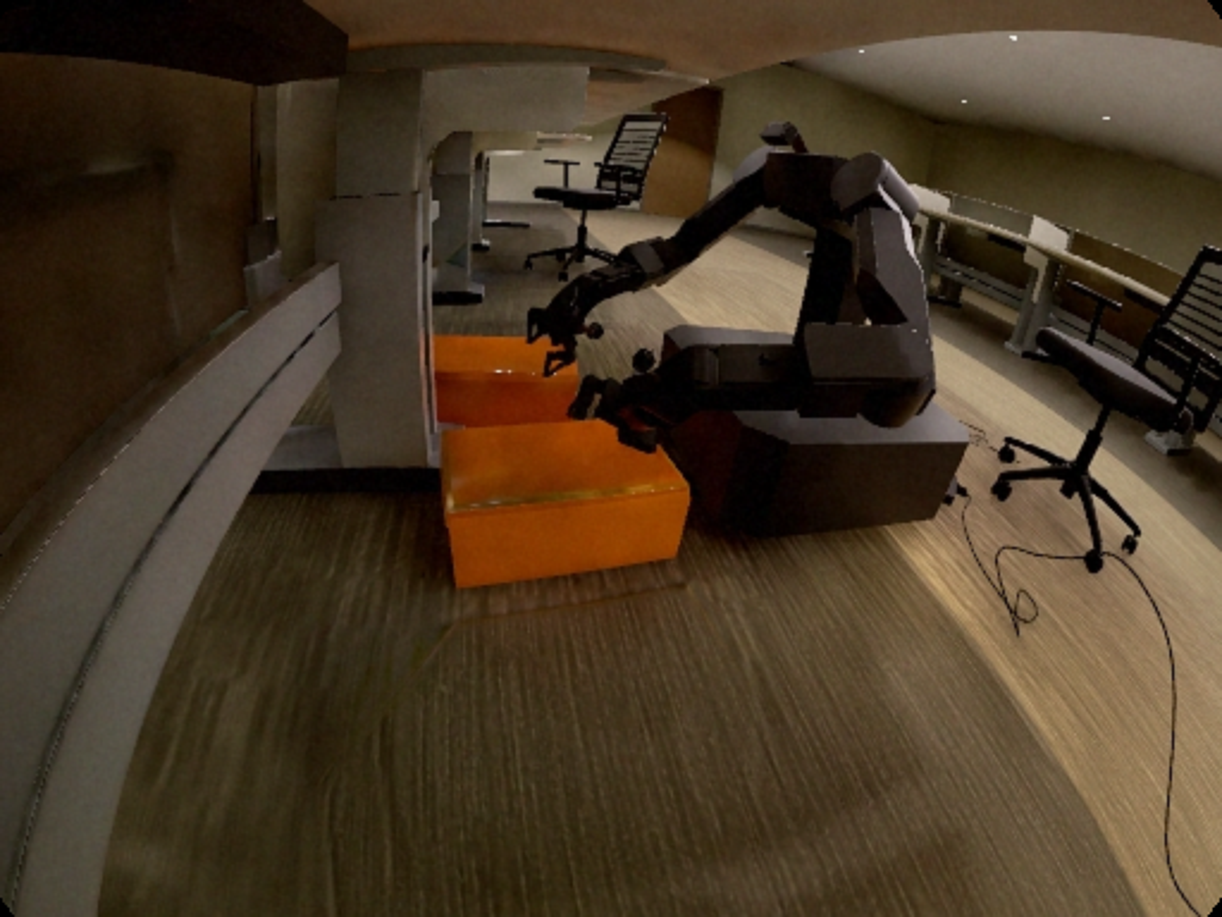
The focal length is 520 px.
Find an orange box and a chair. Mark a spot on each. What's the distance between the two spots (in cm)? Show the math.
Orange box: at (545, 552), depth ≈ 83.0 cm
Chair: at (1168, 388), depth ≈ 91.2 cm
Offset in the image plane ≈ 185.1 cm
Depth offset = 91.2 - 83.0 = 8.2 cm
Distance = √(offset in the image plane² + depth offset²) = √(185.1² + 8.2²) = 185.3 cm
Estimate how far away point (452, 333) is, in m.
1.86
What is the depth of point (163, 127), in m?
0.40
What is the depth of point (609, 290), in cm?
113.0
